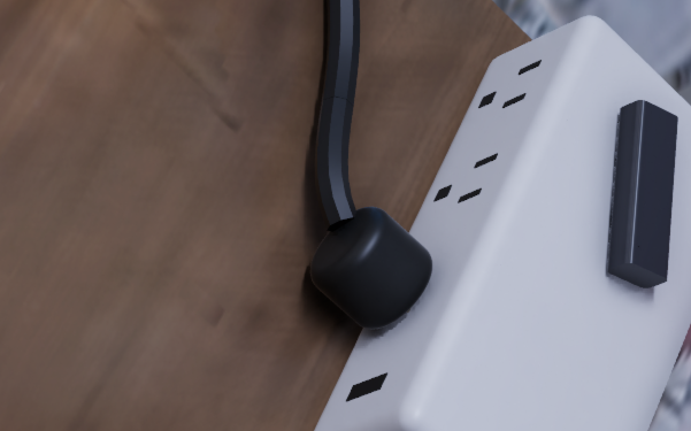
need distance the small black block at [644, 207] to pixel [239, 167]
In centimeters, please. Roughly is fine. Tell me briefly.

The distance of the small black block at [644, 207] from pixel [239, 167] is about 10 centimetres.

If I'm looking through this camera, how far away is pixel [239, 167]? In centimeters, please. Roughly is fine. Tell me briefly.

Relative to the camera, pixel [239, 167] sits at a depth of 80 centimetres.

What's the 3D distance pixel [580, 191] to pixel [488, 231]? In centimeters, please. Roughly is fine. Tell me briefly.

Pixel [580, 191] and pixel [488, 231] sit about 3 centimetres from each other.

